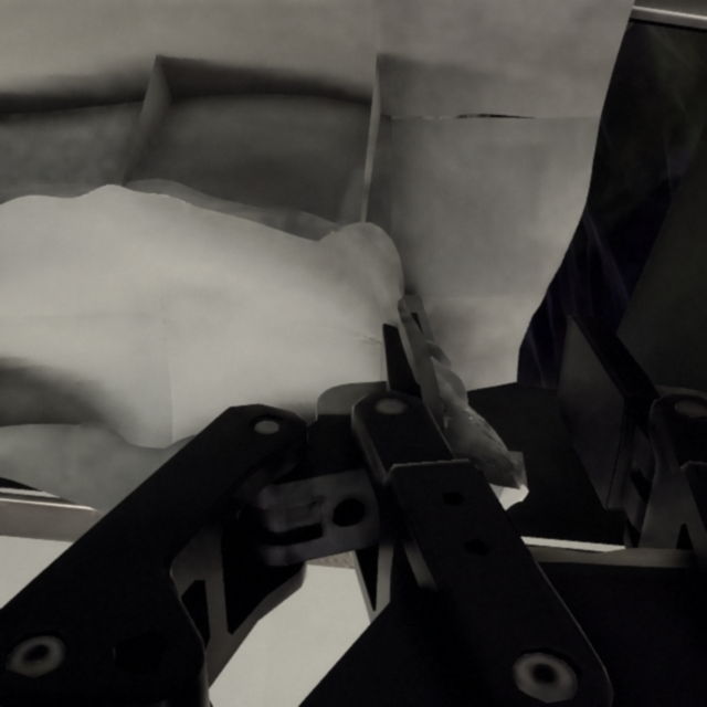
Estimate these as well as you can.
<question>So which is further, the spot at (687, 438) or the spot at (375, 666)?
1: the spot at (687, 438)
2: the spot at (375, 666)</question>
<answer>1</answer>
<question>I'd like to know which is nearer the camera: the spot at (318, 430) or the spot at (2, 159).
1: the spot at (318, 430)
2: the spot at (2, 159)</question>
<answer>1</answer>
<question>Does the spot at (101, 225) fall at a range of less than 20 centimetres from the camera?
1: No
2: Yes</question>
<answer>2</answer>
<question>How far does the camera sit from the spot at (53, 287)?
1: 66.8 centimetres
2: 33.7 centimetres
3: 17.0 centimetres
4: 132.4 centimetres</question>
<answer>3</answer>
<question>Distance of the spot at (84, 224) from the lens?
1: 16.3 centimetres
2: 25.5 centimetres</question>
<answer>1</answer>
